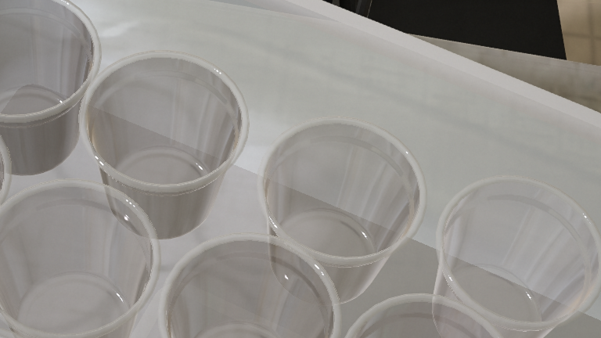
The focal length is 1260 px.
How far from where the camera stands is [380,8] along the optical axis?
1054 millimetres

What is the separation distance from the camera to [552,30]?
106.4cm

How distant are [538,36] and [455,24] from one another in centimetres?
7.1

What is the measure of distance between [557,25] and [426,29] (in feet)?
0.38

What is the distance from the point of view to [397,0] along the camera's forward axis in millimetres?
1061

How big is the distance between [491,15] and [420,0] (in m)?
0.06

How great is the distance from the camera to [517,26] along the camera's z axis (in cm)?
106.2

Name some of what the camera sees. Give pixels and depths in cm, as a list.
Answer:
- clear cup (176, 156): 37.3 cm

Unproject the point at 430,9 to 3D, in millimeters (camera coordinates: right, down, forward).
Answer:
(109, -134, 1060)

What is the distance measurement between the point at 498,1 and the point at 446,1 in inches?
1.78

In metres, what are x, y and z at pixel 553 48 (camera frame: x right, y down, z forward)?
(0.211, -0.100, 1.053)

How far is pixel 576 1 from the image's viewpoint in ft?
4.93

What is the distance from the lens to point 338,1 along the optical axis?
103.4cm

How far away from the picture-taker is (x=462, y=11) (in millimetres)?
1063

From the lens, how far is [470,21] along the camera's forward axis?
1.06 m
